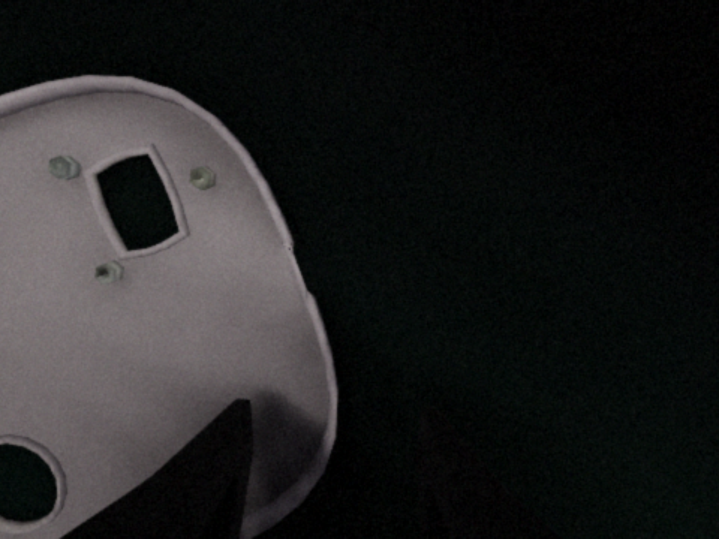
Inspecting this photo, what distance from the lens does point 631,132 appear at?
0.114m

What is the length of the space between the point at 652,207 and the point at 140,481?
0.439 feet

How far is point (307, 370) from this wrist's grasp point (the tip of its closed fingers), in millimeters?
14

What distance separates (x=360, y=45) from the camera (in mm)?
110

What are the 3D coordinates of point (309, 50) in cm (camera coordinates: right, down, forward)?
(-1.1, -4.7, 11.0)

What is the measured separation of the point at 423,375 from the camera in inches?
4.76

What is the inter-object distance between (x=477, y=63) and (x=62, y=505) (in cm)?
13.9

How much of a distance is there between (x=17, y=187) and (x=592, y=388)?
0.452ft

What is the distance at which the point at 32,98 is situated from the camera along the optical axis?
103 millimetres

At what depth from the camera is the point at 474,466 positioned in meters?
0.081

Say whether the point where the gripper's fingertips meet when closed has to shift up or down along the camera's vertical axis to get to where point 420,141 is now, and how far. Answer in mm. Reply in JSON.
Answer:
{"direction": "up", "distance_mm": 61}

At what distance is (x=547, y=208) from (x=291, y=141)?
0.059 metres

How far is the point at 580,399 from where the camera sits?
0.122 meters

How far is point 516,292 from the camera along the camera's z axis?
11.8cm

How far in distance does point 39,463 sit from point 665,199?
15.9cm

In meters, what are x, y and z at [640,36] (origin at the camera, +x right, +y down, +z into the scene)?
(0.060, -0.049, 0.111)

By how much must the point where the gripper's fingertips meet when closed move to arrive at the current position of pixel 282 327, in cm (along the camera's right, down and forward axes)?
(-1.2, -2.0, 0.6)

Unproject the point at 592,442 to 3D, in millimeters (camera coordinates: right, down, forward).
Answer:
(56, 41, 124)

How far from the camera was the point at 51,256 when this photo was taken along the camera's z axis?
112 millimetres

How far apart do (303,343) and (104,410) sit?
1.94 inches

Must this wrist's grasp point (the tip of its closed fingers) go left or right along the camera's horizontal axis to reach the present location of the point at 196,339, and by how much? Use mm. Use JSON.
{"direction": "left", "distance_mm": 32}

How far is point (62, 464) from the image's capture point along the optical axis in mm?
119
